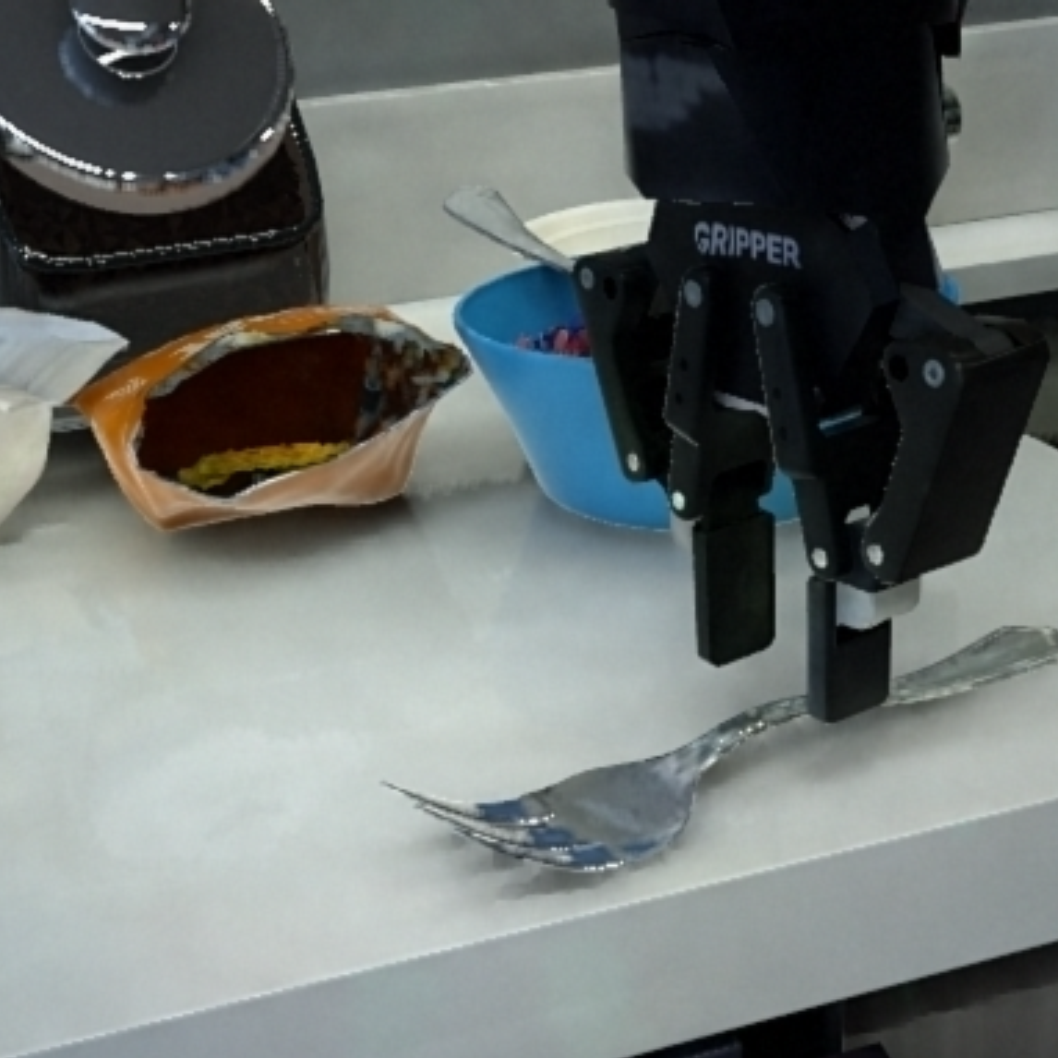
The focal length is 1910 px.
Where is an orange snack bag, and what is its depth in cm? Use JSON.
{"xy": [286, 402], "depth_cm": 73.1}
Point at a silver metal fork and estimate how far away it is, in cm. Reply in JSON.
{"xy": [599, 807], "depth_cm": 46.6}
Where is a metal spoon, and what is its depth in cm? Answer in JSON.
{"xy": [474, 209], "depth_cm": 76.9}
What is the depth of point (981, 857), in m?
0.461
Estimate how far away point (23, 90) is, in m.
0.683
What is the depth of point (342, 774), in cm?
49.7
